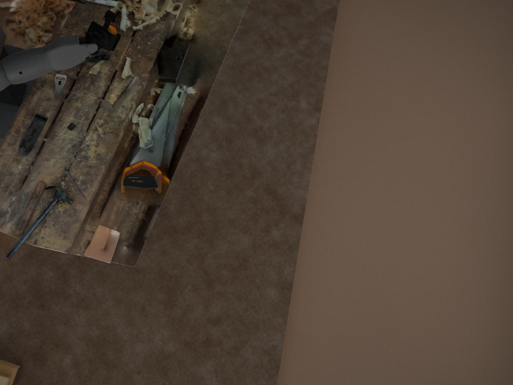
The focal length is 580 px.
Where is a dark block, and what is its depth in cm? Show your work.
Pixel: (171, 56)
Opposite edges: (162, 82), (179, 37)
Apparent size = sqrt((179 - 162)^2 + (82 - 37)^2) = 48 px
True size: about 21.0 cm
Distance = focal length * true size / apparent size = 580 * 21.0 / 48 = 253.8 cm
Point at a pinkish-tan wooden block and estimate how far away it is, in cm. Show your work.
Pixel: (95, 250)
Opposite edges: (96, 259), (107, 227)
Apparent size = sqrt((107 - 96)^2 + (259 - 227)^2) = 34 px
True size: about 12.8 cm
Distance = focal length * true size / apparent size = 580 * 12.8 / 34 = 218.4 cm
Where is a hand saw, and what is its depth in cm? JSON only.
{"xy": [153, 160], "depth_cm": 232.9}
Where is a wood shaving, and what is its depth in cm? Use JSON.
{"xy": [144, 135], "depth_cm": 234.1}
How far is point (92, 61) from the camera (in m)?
2.388
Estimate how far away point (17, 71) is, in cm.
199.9
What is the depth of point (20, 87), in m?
2.891
